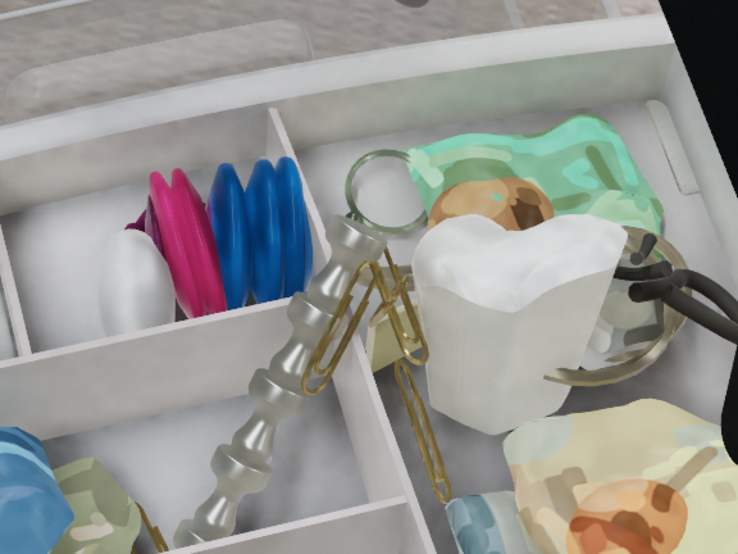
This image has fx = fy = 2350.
From where the camera stands, is the point at <701, 23> or the point at <213, 536> closer?
A) the point at <701, 23>
B) the point at <213, 536>

A

Could you estimate how far the point at <582, 478> is from the camera?
A) 865 mm
B) 419 mm

B

please estimate depth for the point at <113, 384>
A) 434 mm
B) 881 mm

A

